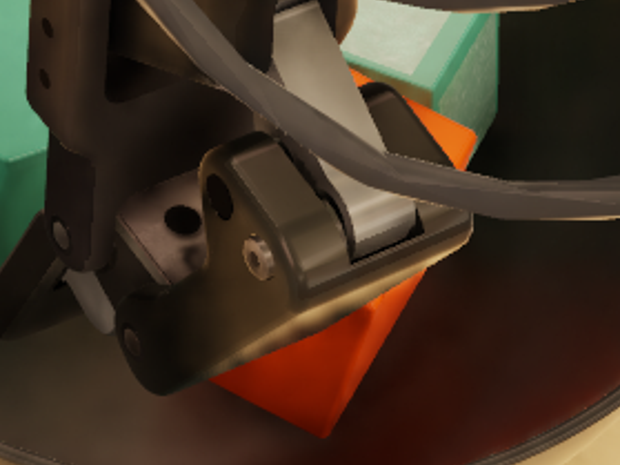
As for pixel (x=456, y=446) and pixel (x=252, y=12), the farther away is pixel (x=456, y=446).
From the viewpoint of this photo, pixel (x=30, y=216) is 29 in away.
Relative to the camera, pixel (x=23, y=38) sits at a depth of 29 in.
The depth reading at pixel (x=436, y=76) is 29 in.
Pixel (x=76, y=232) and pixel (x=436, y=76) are 3 in apart.
